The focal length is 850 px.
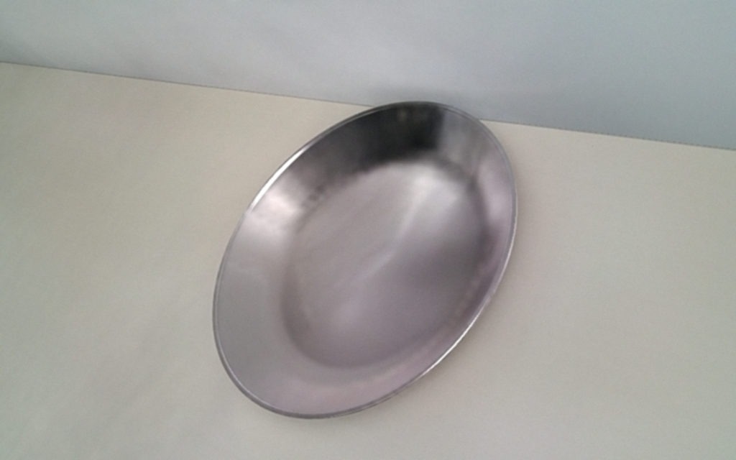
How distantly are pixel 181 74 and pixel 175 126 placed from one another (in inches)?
1.76

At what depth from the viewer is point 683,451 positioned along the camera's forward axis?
33.5 cm

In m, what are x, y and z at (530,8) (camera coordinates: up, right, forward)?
(0.097, 0.071, 0.371)

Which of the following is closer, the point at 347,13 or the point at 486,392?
the point at 486,392

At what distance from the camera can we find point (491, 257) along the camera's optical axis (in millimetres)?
422

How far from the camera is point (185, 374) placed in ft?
1.698

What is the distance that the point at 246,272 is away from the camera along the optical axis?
515 millimetres

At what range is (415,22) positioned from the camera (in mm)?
430

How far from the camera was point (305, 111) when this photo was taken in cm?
58.8

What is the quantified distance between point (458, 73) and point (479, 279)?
113 millimetres

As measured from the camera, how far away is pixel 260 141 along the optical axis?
59.9 centimetres

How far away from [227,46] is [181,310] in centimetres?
18.3

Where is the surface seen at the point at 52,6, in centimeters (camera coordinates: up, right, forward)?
(18.2, -25.6, 68.9)

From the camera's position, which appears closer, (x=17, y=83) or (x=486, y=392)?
(x=486, y=392)

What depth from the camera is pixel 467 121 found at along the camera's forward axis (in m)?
0.465

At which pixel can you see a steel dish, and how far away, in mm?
[330, 298], 480 mm

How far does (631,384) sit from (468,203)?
0.140m

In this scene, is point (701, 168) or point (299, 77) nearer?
point (701, 168)
